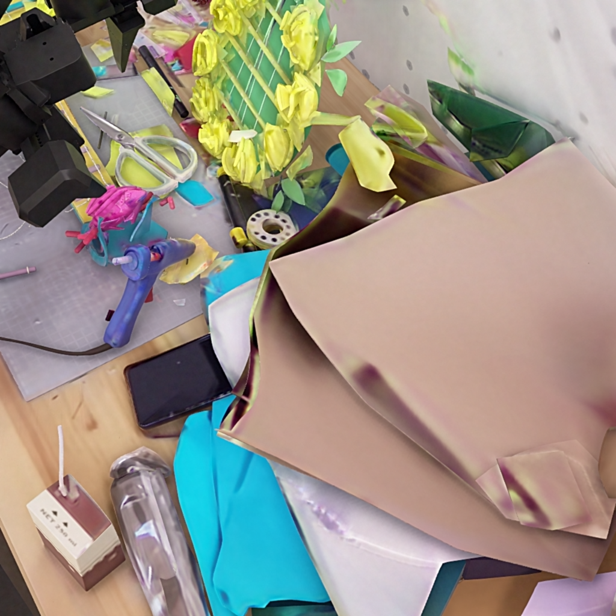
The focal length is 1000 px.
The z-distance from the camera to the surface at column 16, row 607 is 1.093 meters.
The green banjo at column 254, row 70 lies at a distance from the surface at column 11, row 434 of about 0.459 meters.
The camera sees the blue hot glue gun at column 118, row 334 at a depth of 0.978 meters.
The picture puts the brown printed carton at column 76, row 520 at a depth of 0.803 meters.
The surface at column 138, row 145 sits 1.145 meters from the camera.
